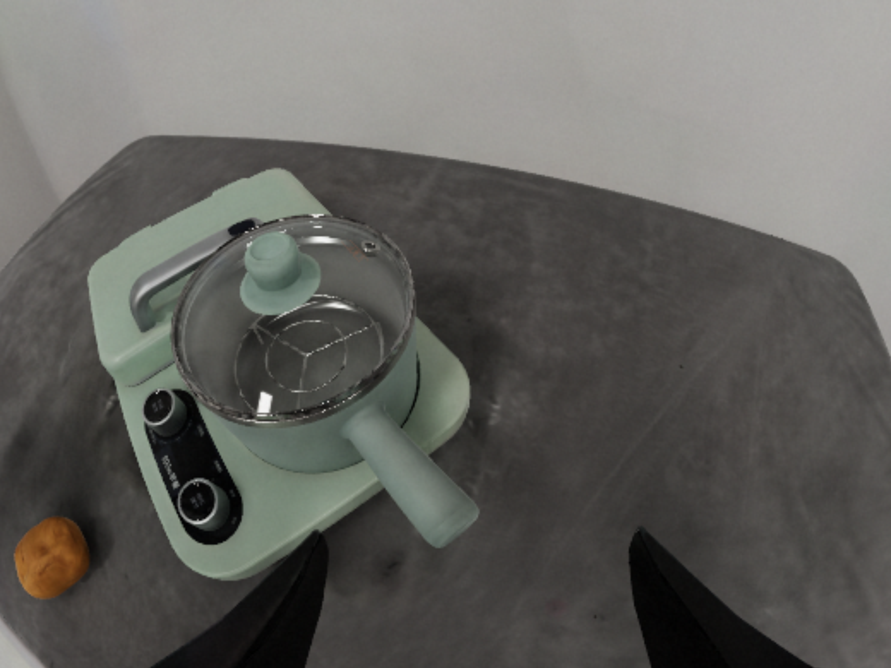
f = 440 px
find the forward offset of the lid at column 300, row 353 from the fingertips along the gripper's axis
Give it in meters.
0.116 meters
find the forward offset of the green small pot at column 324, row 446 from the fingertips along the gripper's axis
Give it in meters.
0.118 meters
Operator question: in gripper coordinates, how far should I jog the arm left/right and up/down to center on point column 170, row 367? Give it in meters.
0.254 meters left, 0.062 meters down
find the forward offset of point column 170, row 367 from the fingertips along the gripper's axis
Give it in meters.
0.194 meters
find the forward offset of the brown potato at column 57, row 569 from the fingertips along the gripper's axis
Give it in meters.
0.030 meters
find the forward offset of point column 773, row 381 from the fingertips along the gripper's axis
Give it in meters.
0.266 meters
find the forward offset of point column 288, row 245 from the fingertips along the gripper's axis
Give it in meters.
0.140 meters
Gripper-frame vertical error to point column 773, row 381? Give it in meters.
0.123 meters down
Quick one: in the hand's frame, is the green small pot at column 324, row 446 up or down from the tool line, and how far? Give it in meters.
0.064 meters down
